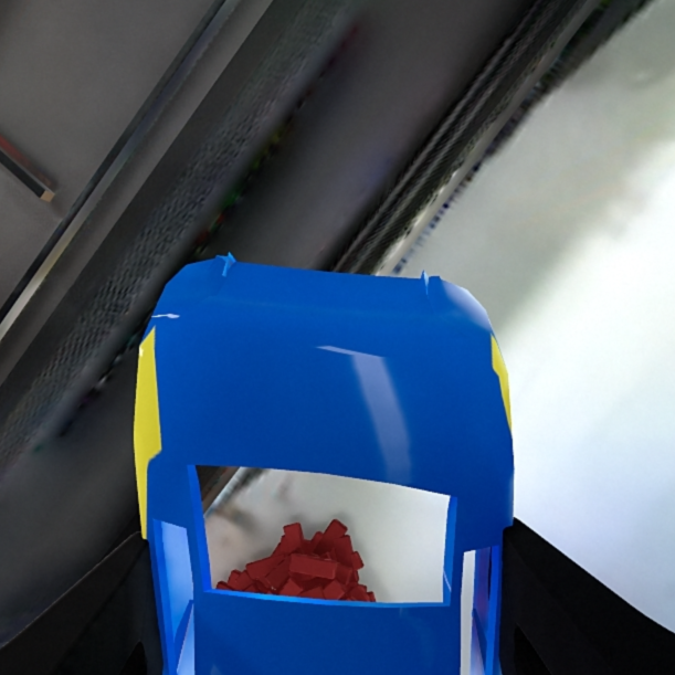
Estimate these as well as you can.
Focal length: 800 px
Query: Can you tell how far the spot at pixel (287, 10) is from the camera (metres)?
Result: 0.164 m or so.
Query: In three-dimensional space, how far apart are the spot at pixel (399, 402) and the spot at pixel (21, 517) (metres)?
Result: About 0.140 m apart.
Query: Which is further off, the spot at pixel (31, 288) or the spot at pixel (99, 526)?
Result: I'd go with the spot at pixel (99, 526).
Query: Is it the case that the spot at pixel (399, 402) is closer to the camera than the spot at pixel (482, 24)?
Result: Yes
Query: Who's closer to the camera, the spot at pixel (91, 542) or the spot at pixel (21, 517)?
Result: The spot at pixel (21, 517) is closer to the camera.
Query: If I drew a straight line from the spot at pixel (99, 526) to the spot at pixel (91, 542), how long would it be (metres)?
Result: About 0.007 m, straight-line.
